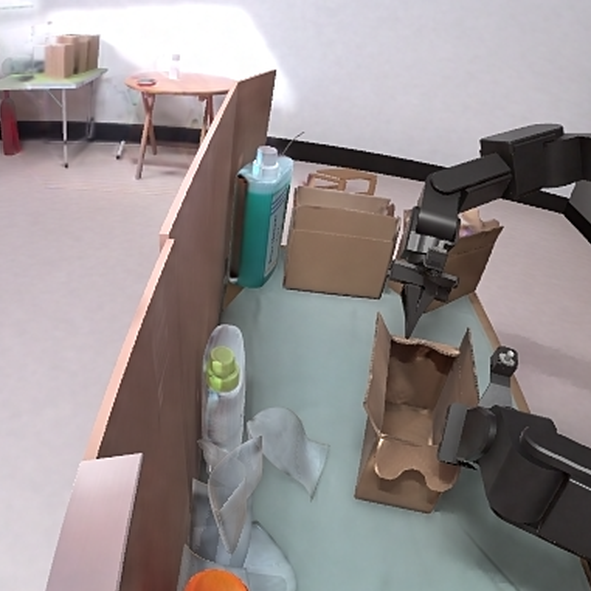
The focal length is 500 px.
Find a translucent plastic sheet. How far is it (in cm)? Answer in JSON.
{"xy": [290, 441], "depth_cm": 69.1}
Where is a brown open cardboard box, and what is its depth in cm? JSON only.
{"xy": [407, 450], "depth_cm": 59.6}
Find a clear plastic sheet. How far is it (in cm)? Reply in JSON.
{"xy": [279, 588], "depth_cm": 55.7}
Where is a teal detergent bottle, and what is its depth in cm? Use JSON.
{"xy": [253, 213], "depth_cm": 93.6}
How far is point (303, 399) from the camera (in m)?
0.822
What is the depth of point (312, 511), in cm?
65.9
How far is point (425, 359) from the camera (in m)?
0.774
